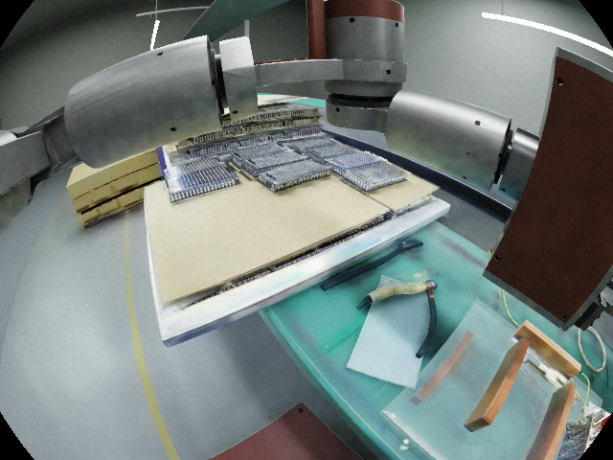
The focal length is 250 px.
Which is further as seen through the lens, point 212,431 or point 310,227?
point 212,431

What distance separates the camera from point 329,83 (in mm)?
163

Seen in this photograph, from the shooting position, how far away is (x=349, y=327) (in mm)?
253

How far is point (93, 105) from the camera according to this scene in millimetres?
95

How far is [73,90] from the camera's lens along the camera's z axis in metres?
0.090

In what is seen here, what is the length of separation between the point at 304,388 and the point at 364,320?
758 millimetres

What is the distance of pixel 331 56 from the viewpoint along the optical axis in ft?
0.477

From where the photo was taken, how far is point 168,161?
581mm

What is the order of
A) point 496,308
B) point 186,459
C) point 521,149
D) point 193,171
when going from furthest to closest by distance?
point 186,459 → point 193,171 → point 496,308 → point 521,149

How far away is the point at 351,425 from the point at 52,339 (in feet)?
5.506

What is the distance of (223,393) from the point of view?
77.4cm

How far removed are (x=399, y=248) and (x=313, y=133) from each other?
0.529 metres

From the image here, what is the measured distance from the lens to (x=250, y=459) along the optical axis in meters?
0.388

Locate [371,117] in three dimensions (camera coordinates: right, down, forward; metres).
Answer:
(0.048, -0.083, 0.164)

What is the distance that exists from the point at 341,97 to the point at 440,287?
27.1 cm

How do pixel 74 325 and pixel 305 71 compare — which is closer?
pixel 305 71

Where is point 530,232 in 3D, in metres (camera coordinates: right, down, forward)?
(0.131, 0.001, 0.102)
